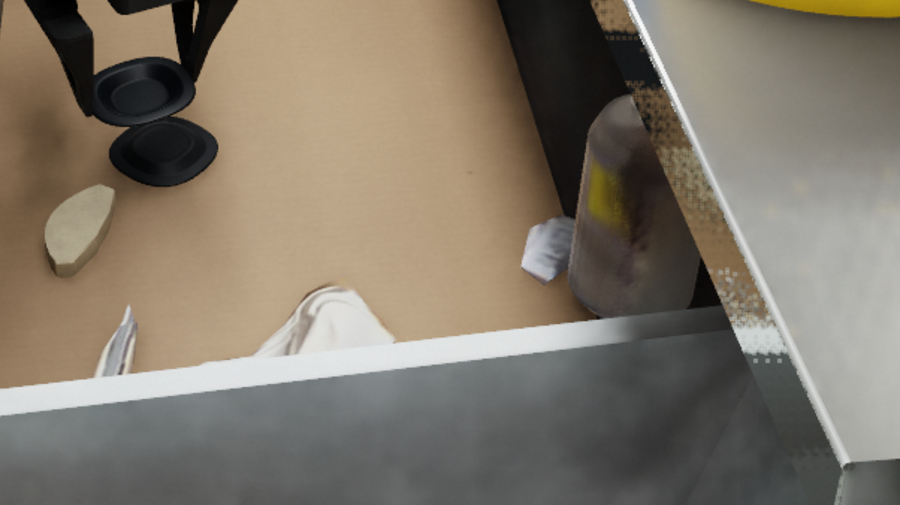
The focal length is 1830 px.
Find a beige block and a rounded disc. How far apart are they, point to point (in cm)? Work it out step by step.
Beige block: at (90, 224), depth ≈ 100.2 cm
Rounded disc: at (148, 78), depth ≈ 104.8 cm
Offset across the image ≈ 8.4 cm
Depth offset = 104.8 - 100.2 = 4.6 cm
Total distance = sqrt(offset across the image^2 + depth offset^2) = sqrt(8.4^2 + 4.6^2) = 9.6 cm
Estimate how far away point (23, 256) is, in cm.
99.7
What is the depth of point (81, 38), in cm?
95.6
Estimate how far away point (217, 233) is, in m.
1.01
